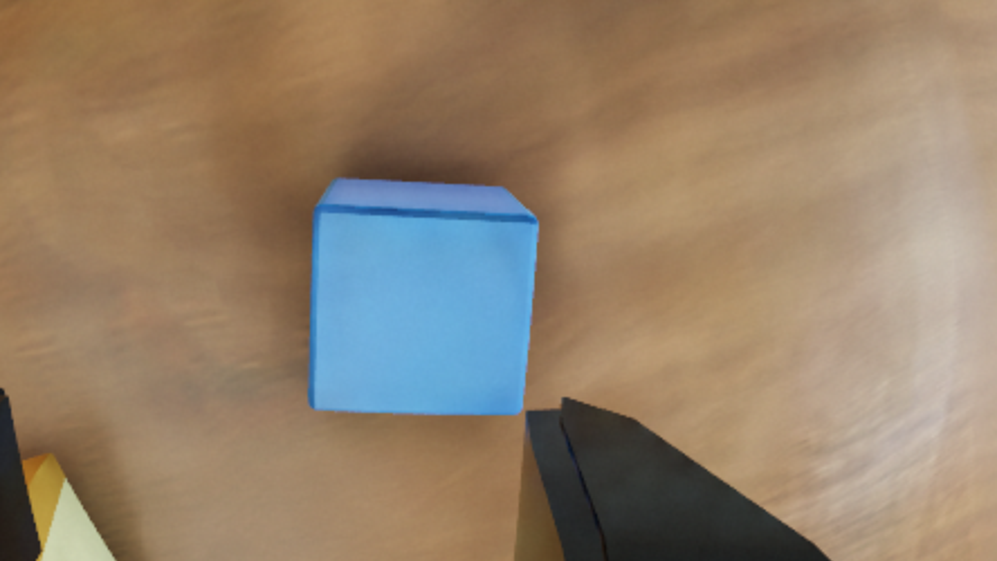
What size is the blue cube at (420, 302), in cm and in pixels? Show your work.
True size ≈ 3.4 cm
Edges: (415, 412), (427, 184)
Apparent size = √((427 − 415)² + (412 − 184)²) = 228 px
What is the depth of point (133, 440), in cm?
13.0
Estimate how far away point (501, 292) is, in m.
0.096
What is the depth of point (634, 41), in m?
0.119
